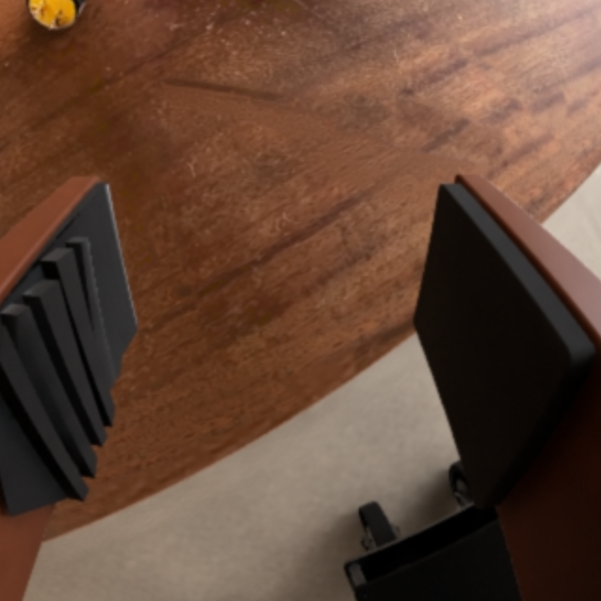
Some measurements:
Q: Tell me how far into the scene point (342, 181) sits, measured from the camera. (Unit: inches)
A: Roughly 9.9 inches
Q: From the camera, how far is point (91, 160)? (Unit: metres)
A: Roughly 0.231 metres
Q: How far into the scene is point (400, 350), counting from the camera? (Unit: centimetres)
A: Roughly 109.0 centimetres
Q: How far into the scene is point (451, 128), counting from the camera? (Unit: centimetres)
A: Roughly 26.2 centimetres
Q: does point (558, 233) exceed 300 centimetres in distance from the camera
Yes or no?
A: No
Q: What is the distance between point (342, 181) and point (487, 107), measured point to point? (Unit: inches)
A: Roughly 4.7 inches
